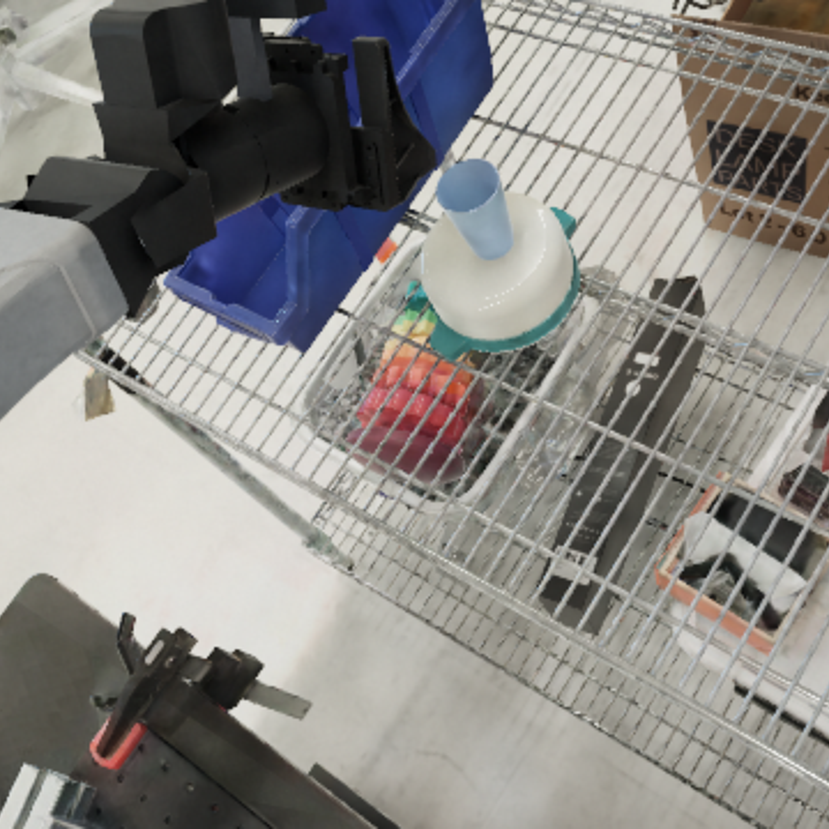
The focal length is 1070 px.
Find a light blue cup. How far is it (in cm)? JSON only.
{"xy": [484, 229], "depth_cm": 79.6}
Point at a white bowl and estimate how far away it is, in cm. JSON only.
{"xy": [470, 312], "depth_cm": 83.0}
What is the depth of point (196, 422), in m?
0.941
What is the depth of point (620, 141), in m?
1.841
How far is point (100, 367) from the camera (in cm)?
100.8
